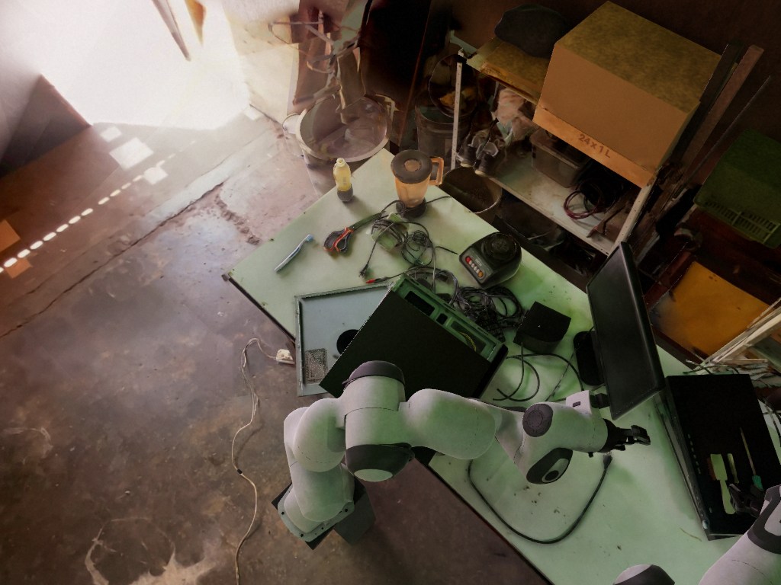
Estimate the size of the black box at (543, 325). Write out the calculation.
Physical span ≈ 15.1 cm
Edge pixels: (531, 351), (552, 309)
Span in the image = √((552 − 531)² + (351 − 309)²) = 47 px
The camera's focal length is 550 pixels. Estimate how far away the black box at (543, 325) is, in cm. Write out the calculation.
Depth = focal length × physical span ÷ span in the image = 550 × 15.1 ÷ 47 = 176.7 cm
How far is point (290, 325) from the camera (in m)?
1.81
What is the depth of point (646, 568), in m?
0.90
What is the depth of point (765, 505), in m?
1.08
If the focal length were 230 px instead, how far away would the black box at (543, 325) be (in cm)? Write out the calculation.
Depth = focal length × physical span ÷ span in the image = 230 × 15.1 ÷ 47 = 73.9 cm
